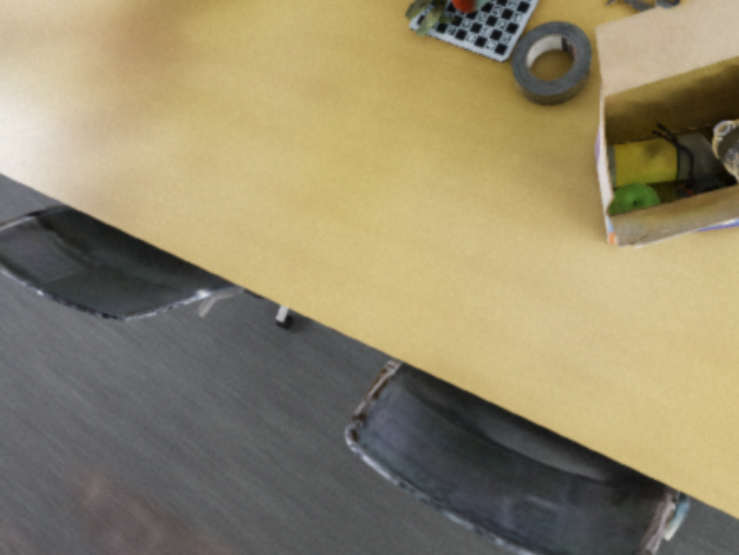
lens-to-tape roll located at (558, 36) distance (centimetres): 112.0
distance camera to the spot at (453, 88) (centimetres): 121.3
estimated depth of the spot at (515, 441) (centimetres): 111.6
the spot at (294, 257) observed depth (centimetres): 125.9
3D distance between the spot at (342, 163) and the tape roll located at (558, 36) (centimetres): 42.9
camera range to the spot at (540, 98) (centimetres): 112.7
